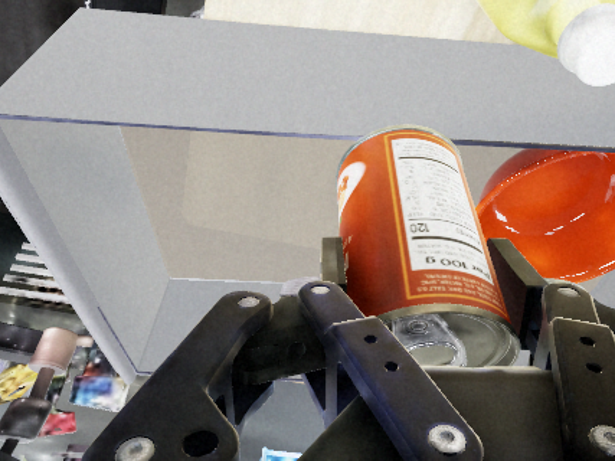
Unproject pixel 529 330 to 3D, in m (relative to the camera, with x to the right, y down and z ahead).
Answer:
(0.063, 0.029, 0.131)

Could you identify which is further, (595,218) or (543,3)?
(595,218)

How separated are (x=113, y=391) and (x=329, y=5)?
185.0cm

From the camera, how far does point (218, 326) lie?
0.352 ft

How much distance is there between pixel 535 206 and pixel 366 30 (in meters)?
0.226

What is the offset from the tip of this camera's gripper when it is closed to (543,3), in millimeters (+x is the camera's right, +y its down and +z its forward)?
(67, -112, 33)

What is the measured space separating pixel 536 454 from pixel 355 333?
0.125 feet

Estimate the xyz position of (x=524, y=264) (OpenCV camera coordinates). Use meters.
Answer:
(0.067, 0.010, 0.142)

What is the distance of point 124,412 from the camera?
0.083 meters

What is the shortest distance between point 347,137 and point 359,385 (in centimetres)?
16.2

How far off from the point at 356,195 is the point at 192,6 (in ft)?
4.352

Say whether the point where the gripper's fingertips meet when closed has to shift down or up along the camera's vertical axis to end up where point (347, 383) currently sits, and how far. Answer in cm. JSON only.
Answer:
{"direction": "down", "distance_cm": 2.2}

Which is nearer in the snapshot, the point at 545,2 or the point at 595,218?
the point at 545,2

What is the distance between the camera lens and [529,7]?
0.682ft

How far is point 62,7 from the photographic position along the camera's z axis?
131.6cm

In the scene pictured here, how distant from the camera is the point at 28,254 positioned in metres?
1.802

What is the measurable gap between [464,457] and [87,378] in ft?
6.615

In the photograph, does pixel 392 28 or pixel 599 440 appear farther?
pixel 392 28

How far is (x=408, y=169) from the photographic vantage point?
16.1 cm

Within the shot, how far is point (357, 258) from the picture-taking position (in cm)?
14.8

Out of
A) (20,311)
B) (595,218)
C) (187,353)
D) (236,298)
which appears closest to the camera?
(187,353)

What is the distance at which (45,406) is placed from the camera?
1.411 feet

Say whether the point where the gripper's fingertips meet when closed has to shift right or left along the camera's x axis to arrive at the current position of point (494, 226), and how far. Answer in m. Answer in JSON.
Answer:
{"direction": "right", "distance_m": 0.135}

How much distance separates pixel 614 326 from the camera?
0.378 feet

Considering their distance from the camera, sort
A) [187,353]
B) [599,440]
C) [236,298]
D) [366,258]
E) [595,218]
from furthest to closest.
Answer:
[595,218] → [366,258] → [236,298] → [187,353] → [599,440]

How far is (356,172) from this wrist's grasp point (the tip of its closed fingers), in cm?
3.8

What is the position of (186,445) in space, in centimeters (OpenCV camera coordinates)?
(-2.0, 3.6, 7.8)
